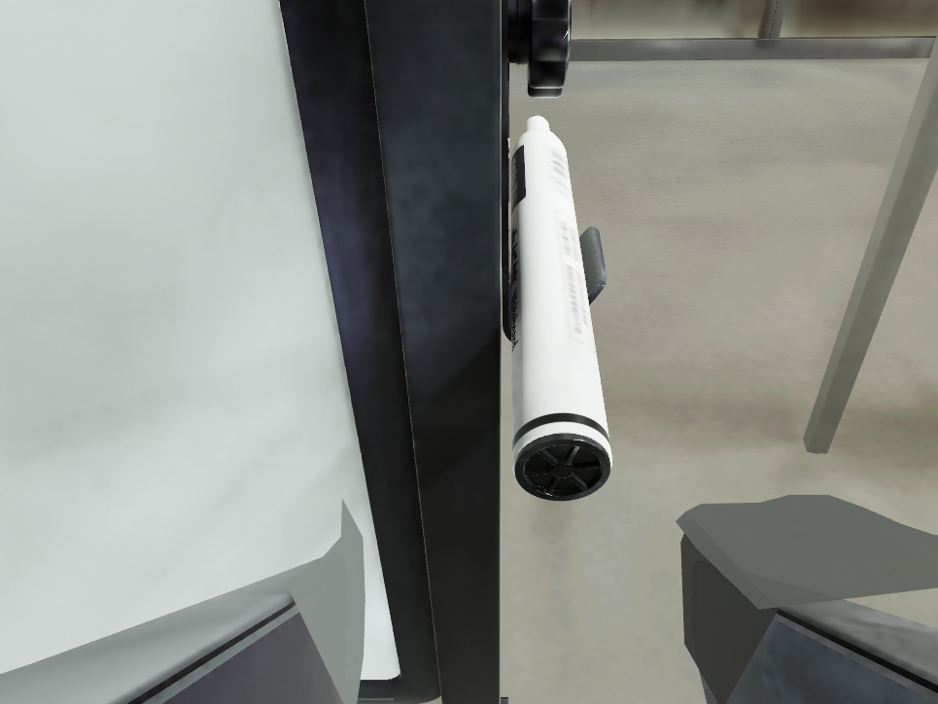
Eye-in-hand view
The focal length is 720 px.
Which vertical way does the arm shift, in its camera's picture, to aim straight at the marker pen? Up
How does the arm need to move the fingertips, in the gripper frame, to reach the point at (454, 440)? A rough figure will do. 1 cm left, 0 cm up and 7 cm forward
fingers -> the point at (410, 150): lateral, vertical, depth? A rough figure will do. 2 cm left, 6 cm up and 4 cm forward
